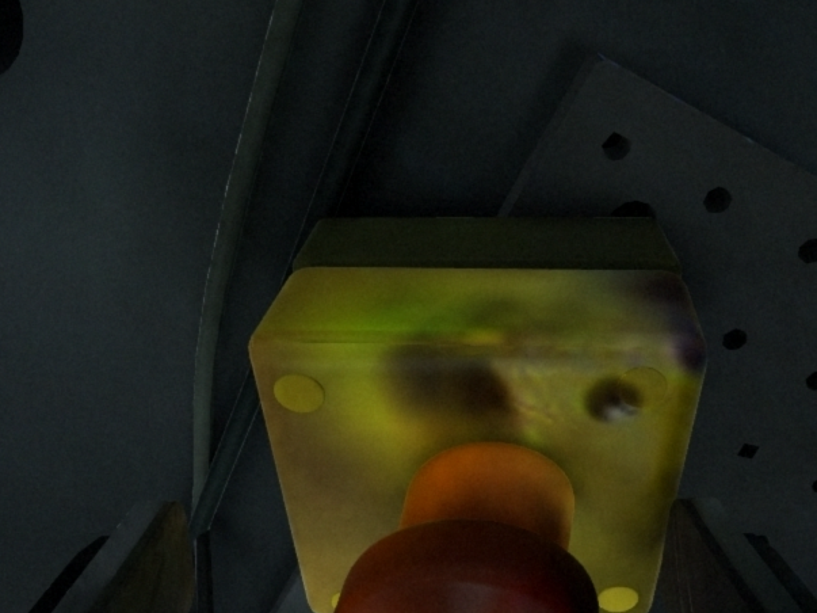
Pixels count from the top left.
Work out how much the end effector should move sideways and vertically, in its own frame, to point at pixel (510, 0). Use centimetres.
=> Right by 1.7 cm, up by 9.3 cm
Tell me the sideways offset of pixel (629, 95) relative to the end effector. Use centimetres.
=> Right by 4.0 cm
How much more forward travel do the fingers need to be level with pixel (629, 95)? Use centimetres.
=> Roughly 2.7 cm
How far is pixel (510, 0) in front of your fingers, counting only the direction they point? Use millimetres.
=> Roughly 34 mm
